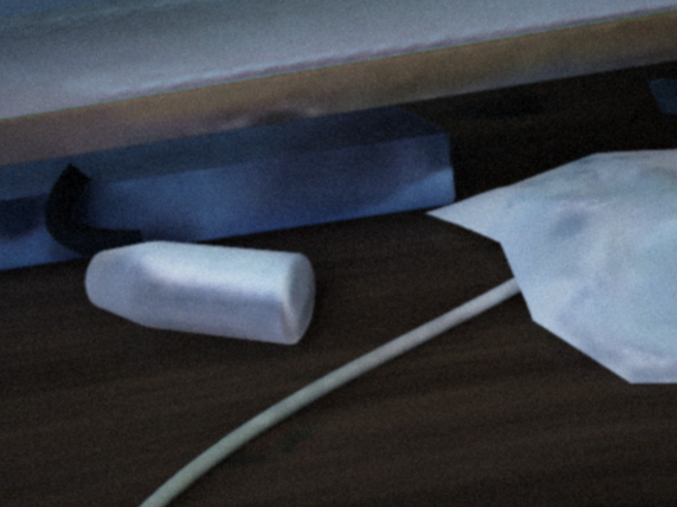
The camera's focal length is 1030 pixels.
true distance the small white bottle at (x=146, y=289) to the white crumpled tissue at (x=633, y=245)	15 cm
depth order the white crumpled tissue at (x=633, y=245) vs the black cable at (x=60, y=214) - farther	the black cable
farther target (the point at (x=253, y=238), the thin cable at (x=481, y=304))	the point at (x=253, y=238)
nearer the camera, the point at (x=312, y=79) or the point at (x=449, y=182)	the point at (x=312, y=79)
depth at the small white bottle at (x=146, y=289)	31 cm
